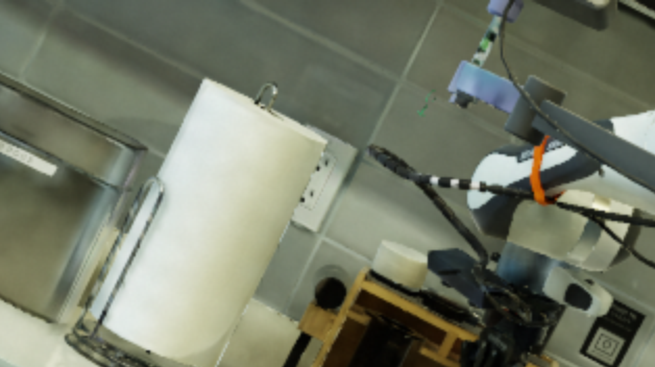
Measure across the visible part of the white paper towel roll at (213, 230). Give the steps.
Physical span ~ 13.4 cm
Edges: (160, 204), (270, 259)
Apparent span = sqrt((270 - 160)**2 + (259 - 204)**2) = 123 px
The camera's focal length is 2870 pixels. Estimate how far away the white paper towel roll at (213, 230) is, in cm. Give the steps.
Depth = focal length * physical span / apparent span = 2870 * 13.4 / 123 = 312.7 cm
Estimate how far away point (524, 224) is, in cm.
293.9
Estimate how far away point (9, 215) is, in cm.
314.5
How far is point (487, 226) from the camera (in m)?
2.949
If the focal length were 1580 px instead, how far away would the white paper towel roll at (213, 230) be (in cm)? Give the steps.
Depth = focal length * physical span / apparent span = 1580 * 13.4 / 123 = 172.1 cm
